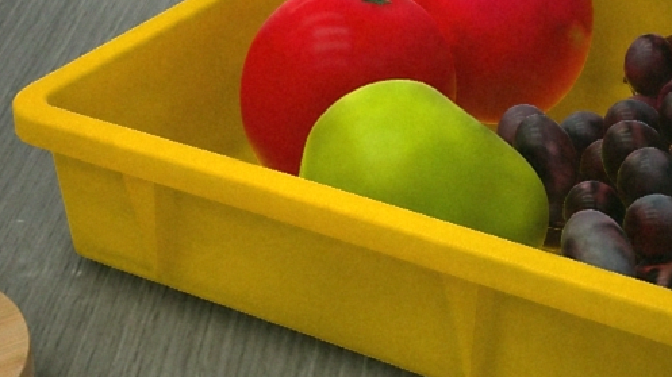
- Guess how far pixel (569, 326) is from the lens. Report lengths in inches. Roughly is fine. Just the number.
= 24
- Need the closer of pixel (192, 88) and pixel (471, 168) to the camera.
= pixel (471, 168)
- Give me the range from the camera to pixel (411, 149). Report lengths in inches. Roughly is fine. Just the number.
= 26
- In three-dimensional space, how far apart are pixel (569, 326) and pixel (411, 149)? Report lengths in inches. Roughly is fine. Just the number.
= 3
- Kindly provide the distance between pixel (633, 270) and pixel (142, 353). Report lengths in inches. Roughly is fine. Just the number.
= 7
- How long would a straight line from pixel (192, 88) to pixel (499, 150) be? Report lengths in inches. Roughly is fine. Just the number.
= 6
